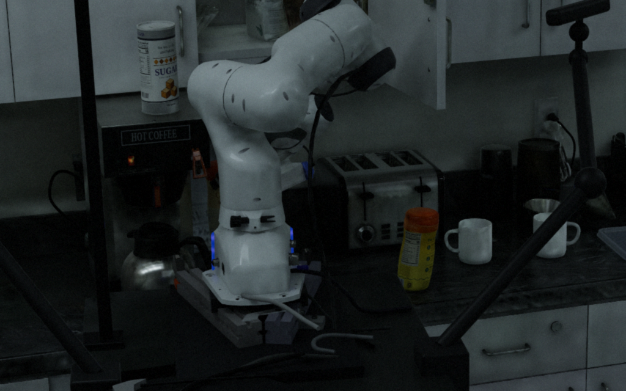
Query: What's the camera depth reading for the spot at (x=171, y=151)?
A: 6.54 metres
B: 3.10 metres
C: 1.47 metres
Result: B
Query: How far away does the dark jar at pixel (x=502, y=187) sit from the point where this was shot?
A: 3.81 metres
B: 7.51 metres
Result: A
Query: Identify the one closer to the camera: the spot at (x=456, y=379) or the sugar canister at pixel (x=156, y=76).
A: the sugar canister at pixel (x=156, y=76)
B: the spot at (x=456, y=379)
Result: B
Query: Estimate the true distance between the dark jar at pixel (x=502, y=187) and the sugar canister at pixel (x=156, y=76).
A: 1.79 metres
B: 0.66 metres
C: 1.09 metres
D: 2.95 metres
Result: C
